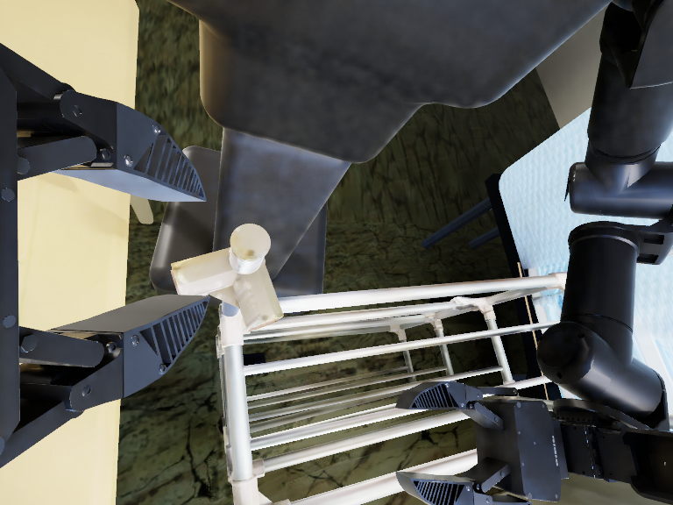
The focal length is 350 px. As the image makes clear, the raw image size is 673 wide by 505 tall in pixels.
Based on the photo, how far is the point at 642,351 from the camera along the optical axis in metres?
0.672

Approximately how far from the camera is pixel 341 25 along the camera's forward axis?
25.0cm

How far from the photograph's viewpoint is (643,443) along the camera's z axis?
290 mm

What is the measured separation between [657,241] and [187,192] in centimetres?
58.0

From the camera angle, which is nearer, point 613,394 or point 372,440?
point 613,394

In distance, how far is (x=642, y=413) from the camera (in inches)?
15.54

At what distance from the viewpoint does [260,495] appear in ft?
1.223

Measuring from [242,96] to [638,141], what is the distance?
44.9cm

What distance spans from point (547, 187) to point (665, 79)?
632 millimetres

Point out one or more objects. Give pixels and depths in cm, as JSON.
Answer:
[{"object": "pipe connector", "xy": [245, 254], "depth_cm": 19.6}, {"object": "black stand", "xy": [504, 228], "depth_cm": 99.9}, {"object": "pole rack", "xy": [232, 332], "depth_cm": 41.2}]

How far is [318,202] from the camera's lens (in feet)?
1.844

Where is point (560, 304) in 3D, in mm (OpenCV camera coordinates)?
(537, 125, 827)

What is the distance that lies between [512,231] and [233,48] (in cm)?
88.8

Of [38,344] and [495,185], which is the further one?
[495,185]

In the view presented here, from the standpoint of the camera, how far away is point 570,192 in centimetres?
49.5

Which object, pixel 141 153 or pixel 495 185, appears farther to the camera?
pixel 495 185

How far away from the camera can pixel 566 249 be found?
81.4 cm

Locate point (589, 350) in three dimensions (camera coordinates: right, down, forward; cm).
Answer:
(27.9, 10.8, 38.1)
